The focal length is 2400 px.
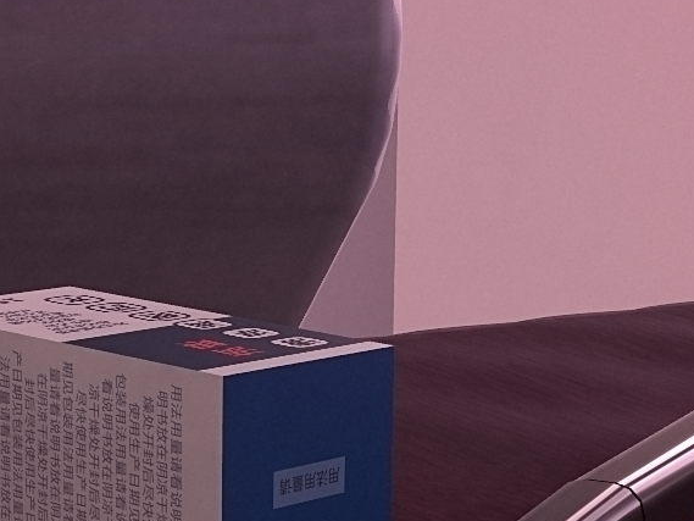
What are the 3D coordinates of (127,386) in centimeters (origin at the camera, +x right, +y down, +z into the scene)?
(-3.0, 1.7, 32.9)

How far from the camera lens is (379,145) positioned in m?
0.60

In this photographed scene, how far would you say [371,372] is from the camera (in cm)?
33.7

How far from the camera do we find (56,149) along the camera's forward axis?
22.07 inches

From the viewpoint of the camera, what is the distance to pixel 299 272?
625 mm

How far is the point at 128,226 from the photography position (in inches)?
23.03

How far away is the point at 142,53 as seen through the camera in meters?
0.56

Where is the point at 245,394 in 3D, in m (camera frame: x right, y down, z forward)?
(-0.013, 0.018, 0.319)

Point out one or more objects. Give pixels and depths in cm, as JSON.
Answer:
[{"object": "printed box", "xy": [232, 439], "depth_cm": 31.8}]

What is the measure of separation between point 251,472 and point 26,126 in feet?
0.81

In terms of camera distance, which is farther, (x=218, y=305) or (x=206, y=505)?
(x=218, y=305)

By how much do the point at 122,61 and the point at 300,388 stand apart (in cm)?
24.6

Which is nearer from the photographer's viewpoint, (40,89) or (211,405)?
(211,405)

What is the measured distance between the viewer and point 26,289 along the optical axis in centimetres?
59.3

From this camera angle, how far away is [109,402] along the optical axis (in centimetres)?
33.2

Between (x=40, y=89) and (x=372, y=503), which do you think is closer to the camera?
(x=372, y=503)

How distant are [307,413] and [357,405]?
1.0 centimetres
